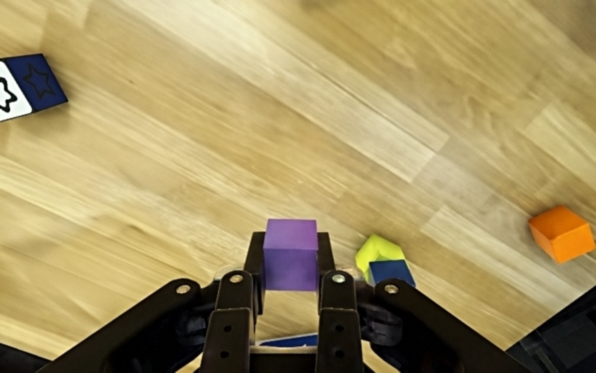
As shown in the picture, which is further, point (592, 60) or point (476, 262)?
point (476, 262)

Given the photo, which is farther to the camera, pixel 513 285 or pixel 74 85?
pixel 513 285

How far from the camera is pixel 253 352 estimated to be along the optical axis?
0.093m

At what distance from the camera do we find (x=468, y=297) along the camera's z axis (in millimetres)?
281

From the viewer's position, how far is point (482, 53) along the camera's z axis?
0.193 meters

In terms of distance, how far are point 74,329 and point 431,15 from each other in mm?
379

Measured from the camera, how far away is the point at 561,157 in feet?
0.731

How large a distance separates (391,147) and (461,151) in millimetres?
48

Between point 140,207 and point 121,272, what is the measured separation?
6.9 centimetres

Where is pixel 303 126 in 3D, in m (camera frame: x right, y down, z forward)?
(0.004, -0.039, 0.213)

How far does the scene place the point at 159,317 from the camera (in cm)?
10.3

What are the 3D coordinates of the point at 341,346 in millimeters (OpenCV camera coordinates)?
(11, 42, 85)

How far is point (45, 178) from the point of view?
230 mm

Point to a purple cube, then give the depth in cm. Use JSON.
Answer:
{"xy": [288, 270], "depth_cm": 15.2}

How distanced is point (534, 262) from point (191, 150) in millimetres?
281

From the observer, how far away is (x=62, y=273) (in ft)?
0.884

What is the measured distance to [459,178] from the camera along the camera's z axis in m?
0.230

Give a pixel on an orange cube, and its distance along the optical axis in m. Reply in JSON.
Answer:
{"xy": [548, 226], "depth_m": 0.231}

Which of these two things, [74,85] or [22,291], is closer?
[74,85]
